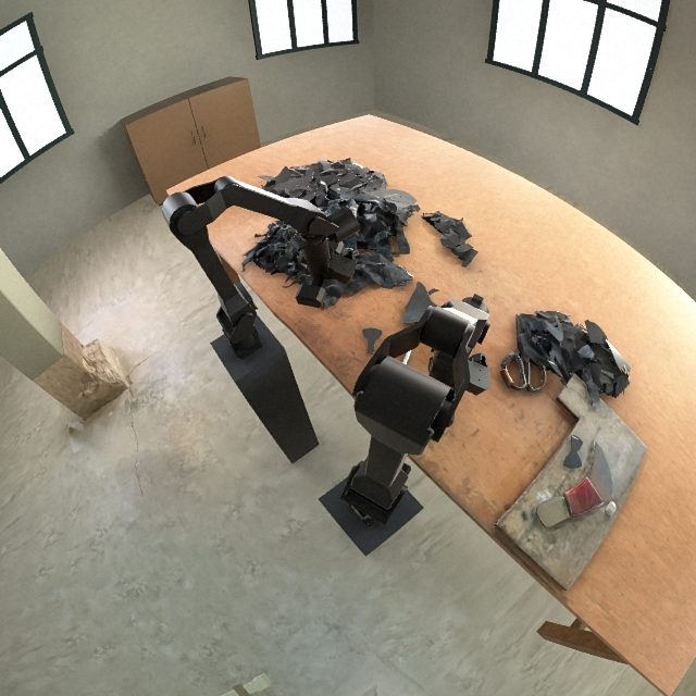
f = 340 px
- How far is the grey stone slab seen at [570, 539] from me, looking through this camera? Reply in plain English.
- From the viewpoint of this photo, the grey stone slab seen at [570, 539] is 492 millimetres away.
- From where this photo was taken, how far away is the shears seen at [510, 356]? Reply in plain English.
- From the lens, the shears seen at [510, 356] are about 728 millimetres away.
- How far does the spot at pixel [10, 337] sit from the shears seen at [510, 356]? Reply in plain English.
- Measured point to point, the shears seen at [510, 356] and the spot at pixel [10, 337] are 1764 millimetres apart.
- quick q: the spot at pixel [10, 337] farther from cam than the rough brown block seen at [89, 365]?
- no
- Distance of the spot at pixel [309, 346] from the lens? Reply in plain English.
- The spot at pixel [309, 346] lies at roughly 783 millimetres from the camera.
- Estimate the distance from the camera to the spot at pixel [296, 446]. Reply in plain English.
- The camera's distance to the spot at pixel [296, 446] comes out to 1230 millimetres.
